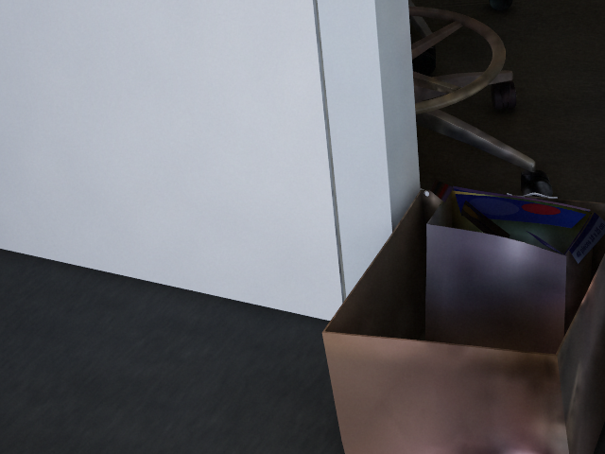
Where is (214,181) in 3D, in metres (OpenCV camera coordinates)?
(-0.160, -0.083, 2.744)

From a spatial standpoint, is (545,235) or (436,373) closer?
(436,373)

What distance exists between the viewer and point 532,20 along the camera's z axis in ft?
12.51

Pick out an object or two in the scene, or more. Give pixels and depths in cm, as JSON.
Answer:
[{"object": "swivel chair", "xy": [432, 115], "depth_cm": 310.1}]

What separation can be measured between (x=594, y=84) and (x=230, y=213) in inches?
43.92

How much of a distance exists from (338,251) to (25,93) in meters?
0.67

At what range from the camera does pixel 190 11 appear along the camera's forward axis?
8.429 feet

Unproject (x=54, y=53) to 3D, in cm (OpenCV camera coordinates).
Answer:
(-45.3, -31.6, 276.5)

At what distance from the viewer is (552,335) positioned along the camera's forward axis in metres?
2.49

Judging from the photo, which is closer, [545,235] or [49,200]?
[545,235]

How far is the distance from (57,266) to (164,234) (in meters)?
0.29

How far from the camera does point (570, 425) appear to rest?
2.28 metres

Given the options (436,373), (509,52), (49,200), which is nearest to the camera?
(436,373)

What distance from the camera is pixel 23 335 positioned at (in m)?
2.84

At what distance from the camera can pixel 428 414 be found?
2.34 m

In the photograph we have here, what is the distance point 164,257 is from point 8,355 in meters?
0.35

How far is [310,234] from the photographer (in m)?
2.70

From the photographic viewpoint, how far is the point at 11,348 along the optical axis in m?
2.81
